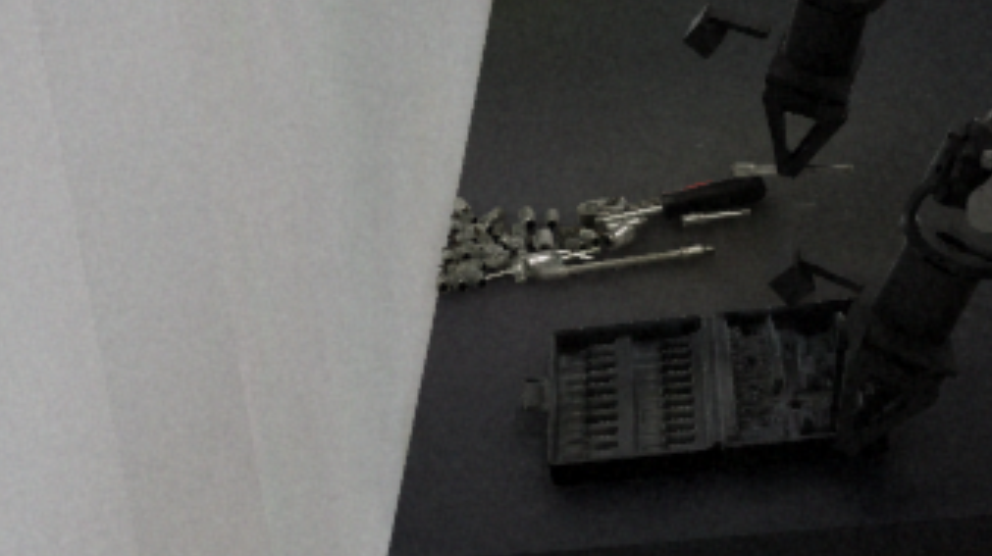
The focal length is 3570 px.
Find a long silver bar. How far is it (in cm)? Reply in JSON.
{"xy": [687, 251], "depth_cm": 284.2}
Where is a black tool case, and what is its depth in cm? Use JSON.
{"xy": [657, 386], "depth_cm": 262.2}
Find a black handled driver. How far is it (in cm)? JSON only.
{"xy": [731, 192], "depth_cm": 291.6}
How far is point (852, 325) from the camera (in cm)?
245.3
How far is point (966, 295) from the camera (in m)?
2.405
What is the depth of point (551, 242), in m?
2.903
